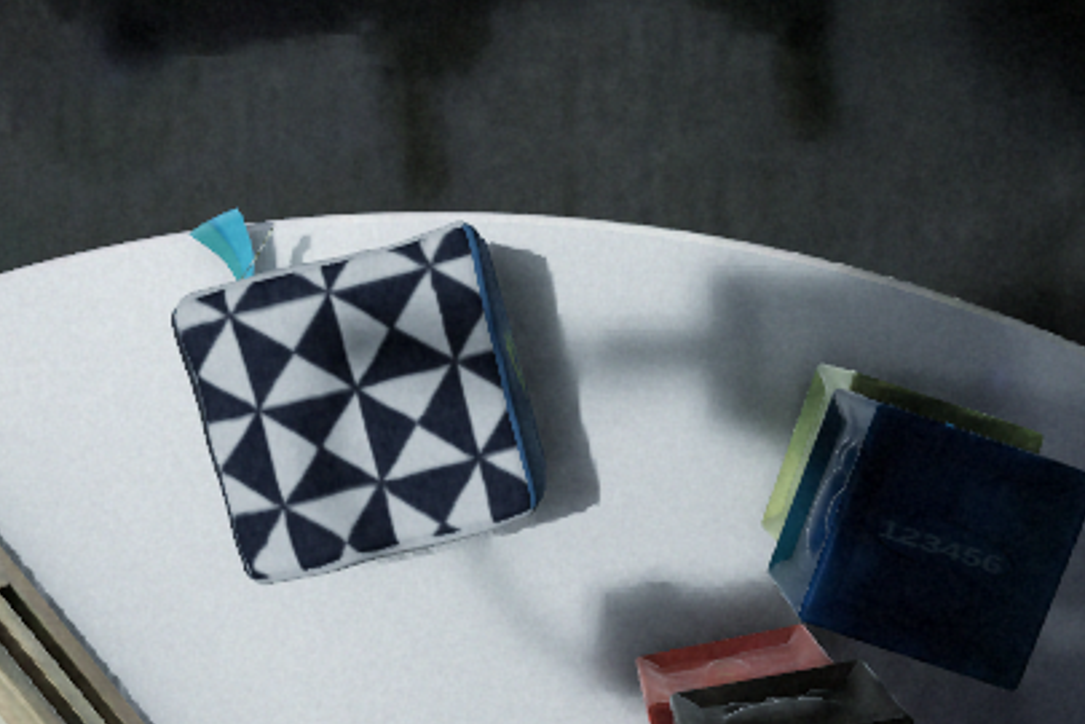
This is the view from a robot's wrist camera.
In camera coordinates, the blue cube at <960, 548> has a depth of 12.4 inches.
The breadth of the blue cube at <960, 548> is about 2.8 inches.
